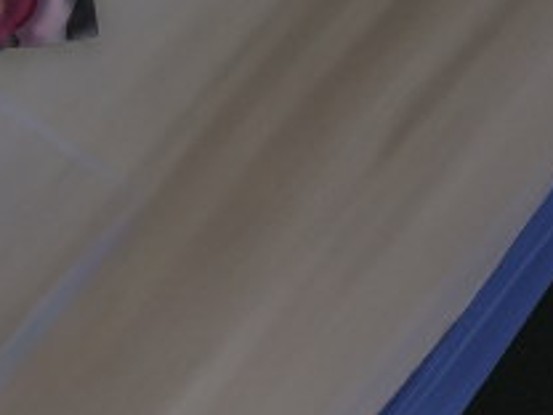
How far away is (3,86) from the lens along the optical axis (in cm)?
55.1

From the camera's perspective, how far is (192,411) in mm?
531

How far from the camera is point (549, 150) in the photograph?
556 mm

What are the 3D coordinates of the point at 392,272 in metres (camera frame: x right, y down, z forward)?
(0.031, 0.018, 0.544)

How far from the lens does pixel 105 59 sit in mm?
555

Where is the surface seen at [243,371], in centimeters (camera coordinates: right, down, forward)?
(-0.9, 4.3, 53.5)

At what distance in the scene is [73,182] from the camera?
54.5 cm

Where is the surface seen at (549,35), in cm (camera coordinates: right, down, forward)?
(7.5, -4.7, 56.5)

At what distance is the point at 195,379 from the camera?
53.3cm

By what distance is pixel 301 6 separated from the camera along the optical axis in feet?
1.847

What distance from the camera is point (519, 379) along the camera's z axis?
129.2 cm

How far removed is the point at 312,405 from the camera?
533mm
